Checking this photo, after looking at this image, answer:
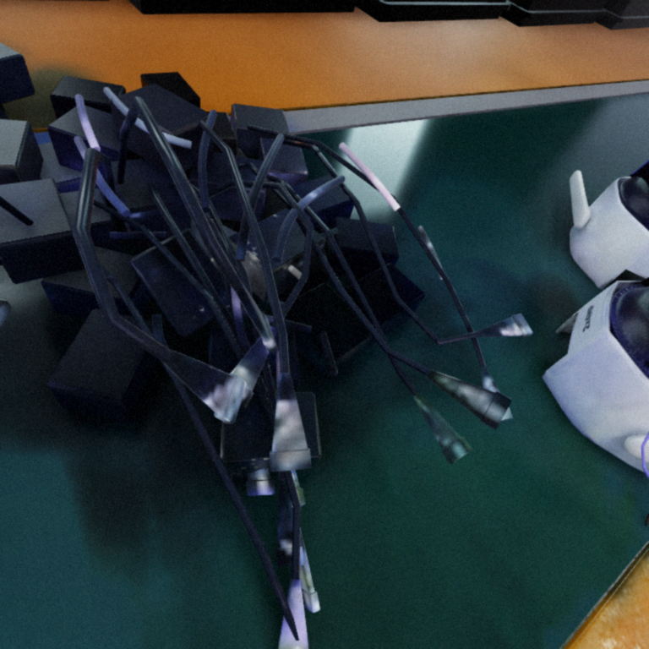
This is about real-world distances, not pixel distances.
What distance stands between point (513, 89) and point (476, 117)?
5.97 inches

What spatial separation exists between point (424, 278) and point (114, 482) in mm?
268

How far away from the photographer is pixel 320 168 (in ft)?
1.358

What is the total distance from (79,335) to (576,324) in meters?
0.332

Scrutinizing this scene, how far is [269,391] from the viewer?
8.13 inches

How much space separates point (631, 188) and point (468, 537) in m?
0.351

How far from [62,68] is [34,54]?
0.036 m

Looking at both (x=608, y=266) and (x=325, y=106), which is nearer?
(x=608, y=266)

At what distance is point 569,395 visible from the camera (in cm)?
28.8

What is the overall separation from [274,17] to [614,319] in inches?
25.26

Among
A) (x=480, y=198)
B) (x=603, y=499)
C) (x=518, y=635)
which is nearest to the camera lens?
(x=518, y=635)

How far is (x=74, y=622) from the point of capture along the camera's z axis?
17.3 centimetres

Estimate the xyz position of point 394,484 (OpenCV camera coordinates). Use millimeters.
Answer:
(41, 94, 237)

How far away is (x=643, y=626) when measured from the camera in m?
0.214

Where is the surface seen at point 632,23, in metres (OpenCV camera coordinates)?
(0.854, -0.835, 1.126)

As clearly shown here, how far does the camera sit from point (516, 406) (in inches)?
11.38

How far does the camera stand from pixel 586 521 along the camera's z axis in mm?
248

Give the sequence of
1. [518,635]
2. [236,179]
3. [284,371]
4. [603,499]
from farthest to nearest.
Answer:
1. [603,499]
2. [518,635]
3. [236,179]
4. [284,371]

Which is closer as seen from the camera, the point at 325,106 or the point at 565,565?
the point at 565,565

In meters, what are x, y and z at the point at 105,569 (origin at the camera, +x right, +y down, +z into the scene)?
(-0.100, 0.112, 0.185)

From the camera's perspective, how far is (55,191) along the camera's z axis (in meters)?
0.234

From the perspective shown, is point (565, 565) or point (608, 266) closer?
point (565, 565)

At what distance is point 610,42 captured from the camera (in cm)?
99.1
